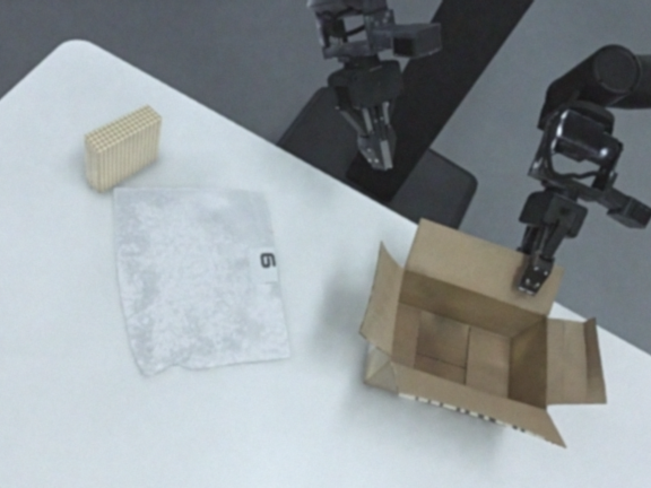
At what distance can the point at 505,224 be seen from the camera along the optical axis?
7.104 feet

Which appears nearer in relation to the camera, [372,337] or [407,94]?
[372,337]

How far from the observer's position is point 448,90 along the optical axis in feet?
4.561

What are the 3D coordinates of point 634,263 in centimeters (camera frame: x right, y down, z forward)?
(109.6, 7.0, 225.7)

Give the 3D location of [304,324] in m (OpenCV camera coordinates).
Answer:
(-0.029, 0.112, 0.879)

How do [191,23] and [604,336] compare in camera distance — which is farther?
[191,23]

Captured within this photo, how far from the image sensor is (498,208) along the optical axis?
2191 millimetres

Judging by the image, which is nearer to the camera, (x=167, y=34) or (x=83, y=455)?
(x=83, y=455)

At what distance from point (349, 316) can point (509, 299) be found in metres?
0.221

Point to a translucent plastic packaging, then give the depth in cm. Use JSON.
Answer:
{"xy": [218, 282], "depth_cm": 86.7}

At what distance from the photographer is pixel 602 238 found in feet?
7.445

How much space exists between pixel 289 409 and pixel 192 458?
13.5cm

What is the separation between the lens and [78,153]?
903mm

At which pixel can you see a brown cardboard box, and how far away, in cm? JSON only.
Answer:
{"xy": [480, 343], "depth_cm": 94.1}

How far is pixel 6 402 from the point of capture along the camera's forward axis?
725mm

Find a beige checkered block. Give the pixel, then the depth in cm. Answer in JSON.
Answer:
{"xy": [111, 147], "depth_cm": 80.9}

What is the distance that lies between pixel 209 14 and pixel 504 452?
6.091 ft

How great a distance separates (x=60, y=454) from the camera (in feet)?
2.350

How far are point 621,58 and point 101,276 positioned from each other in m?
0.745

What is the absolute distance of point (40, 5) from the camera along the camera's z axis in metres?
2.023
